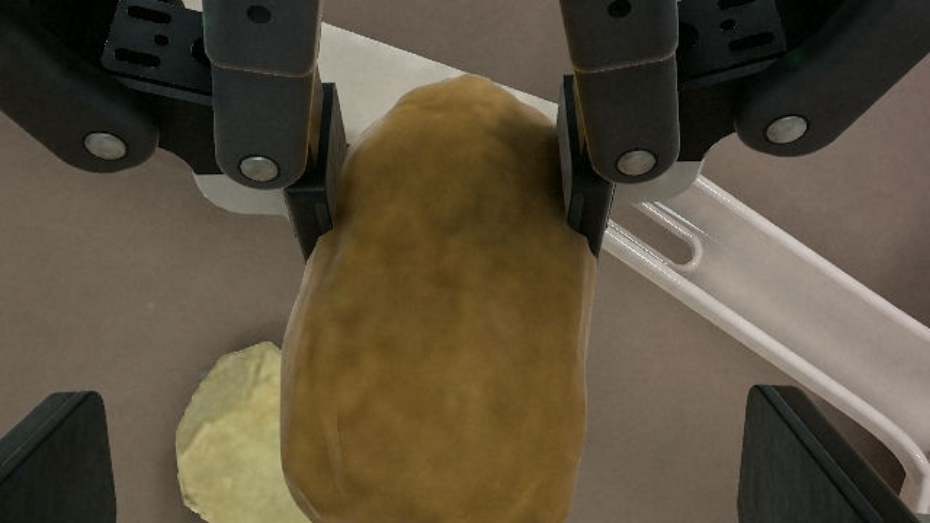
What's the straight-line gap from fingertip to the spot at pixel column 632, row 282, in millimeters? Number only.
200
would 100 millimeters of forward travel leave the gripper short of the spot at pixel column 47, row 266
True or false?
true
Forward distance along the tool axis, fingertips to the spot at pixel column 18, row 288, in millimeters? Number only.
186
Which way is the spot at pixel column 18, row 288 from the fingertips, left or right, and how far, in millimeters?
158 left
